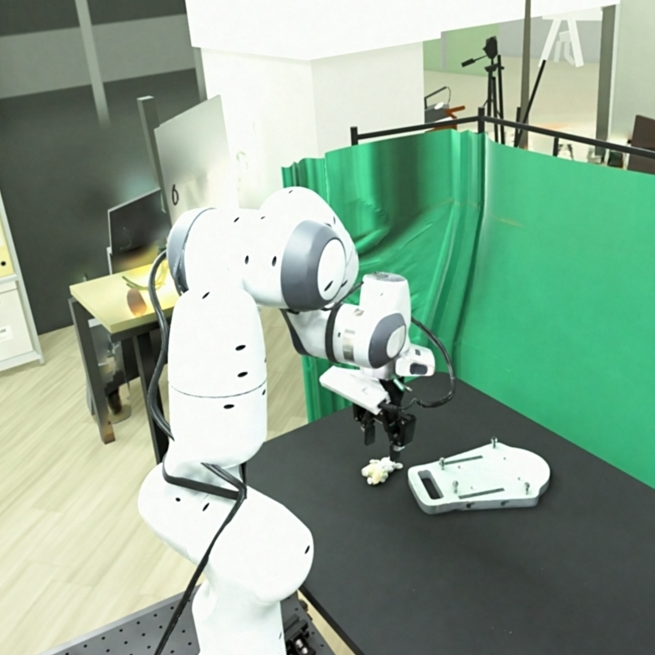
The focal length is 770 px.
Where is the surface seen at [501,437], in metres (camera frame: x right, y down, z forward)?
(0.385, 0.244, 1.715)

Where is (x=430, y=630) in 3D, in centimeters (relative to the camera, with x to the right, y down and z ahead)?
(16.7, 48.9, 125.5)

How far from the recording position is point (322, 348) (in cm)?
124.0

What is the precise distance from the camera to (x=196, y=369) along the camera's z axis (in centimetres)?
81.2

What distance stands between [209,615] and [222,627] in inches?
0.88

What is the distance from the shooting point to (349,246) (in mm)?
1010

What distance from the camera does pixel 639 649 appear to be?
3.926ft

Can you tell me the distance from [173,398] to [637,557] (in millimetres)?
942

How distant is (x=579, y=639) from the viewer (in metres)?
1.220

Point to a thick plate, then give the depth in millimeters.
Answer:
(497, 465), 1593 millimeters

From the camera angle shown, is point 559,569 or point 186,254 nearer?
point 186,254

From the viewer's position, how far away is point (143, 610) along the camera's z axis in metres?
1.344

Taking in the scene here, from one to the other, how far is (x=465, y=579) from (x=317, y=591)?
0.258 meters

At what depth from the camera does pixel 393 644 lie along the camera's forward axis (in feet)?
4.051

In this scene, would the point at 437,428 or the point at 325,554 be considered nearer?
the point at 325,554

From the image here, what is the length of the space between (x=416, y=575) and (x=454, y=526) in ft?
0.487

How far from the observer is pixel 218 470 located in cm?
84.6

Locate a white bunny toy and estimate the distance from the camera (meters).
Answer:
[381,474], 1.596 meters

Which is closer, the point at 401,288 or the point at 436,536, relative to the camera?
the point at 401,288
